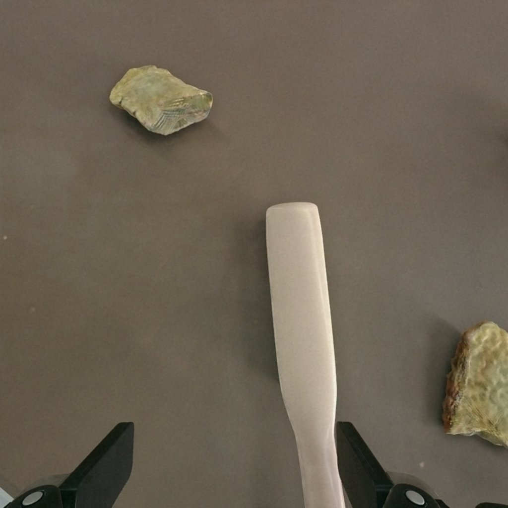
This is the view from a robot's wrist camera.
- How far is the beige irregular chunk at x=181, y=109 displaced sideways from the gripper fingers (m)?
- left: 0.052 m
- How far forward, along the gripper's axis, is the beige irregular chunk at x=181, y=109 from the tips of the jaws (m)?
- 0.070 m
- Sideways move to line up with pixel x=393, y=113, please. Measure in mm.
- right: 139 mm
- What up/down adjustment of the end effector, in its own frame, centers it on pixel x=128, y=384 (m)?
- down: 0.014 m
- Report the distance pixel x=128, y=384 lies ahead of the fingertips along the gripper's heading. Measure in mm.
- 91 mm
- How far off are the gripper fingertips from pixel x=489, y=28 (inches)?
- 16.2 in
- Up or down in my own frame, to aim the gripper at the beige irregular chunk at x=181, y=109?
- up
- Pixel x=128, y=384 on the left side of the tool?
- yes
